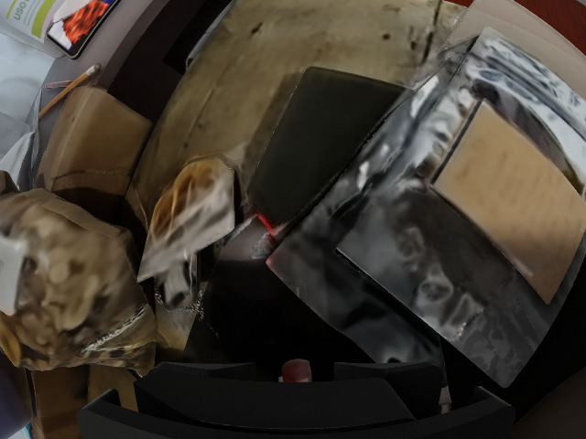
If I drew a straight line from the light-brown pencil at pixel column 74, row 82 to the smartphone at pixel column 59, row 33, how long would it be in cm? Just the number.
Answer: 11.2
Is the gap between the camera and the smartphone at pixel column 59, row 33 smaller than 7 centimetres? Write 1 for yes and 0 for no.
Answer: 0
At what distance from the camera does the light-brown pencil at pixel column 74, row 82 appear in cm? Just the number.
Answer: 16.9
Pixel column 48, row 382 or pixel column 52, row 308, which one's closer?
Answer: pixel column 52, row 308
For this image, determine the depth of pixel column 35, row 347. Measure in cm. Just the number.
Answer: 9.9
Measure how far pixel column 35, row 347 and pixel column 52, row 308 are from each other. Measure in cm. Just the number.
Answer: 3.5
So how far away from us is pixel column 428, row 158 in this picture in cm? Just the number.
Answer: 13.8
